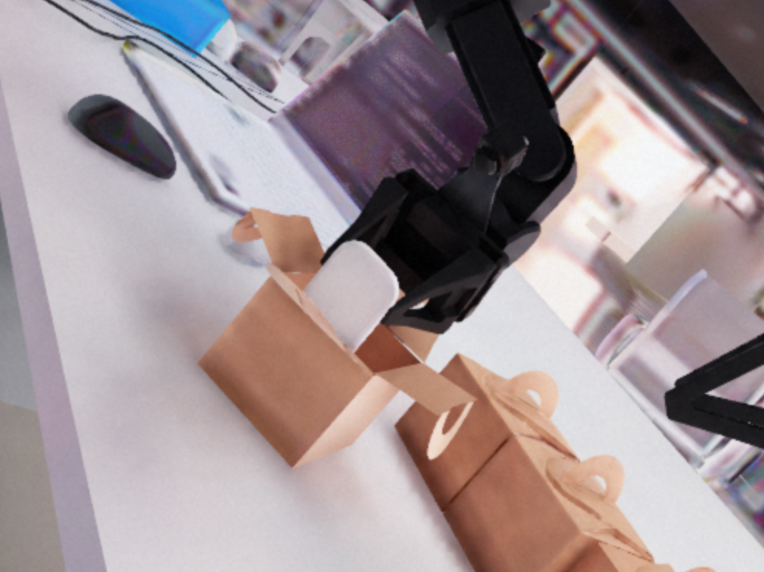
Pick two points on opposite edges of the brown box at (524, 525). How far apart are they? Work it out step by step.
Real size ≈ 12.9 cm
Opposite edges: (465, 553), (624, 479)
Apparent size = sqrt((624 - 465)^2 + (553 - 479)^2) = 175 px
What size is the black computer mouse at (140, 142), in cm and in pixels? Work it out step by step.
Real size ≈ 10.2 cm
Opposite edges: (75, 102), (176, 164)
Apparent size = sqrt((176 - 75)^2 + (164 - 102)^2) = 119 px
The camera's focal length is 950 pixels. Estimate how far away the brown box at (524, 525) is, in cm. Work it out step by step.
Distance from the camera = focal length * real size / apparent size = 950 * 12.9 / 175 = 70.0 cm
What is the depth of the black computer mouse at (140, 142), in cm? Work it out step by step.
Distance from the camera = focal length * real size / apparent size = 950 * 10.2 / 119 = 81.4 cm
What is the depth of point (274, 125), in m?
1.32
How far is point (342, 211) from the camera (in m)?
1.16
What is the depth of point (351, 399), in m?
0.59
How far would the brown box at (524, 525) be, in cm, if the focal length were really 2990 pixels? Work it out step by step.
Distance from the camera = focal length * real size / apparent size = 2990 * 12.9 / 175 = 220.4 cm
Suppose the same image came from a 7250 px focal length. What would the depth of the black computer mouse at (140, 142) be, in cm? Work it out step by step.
Distance from the camera = focal length * real size / apparent size = 7250 * 10.2 / 119 = 621.4 cm
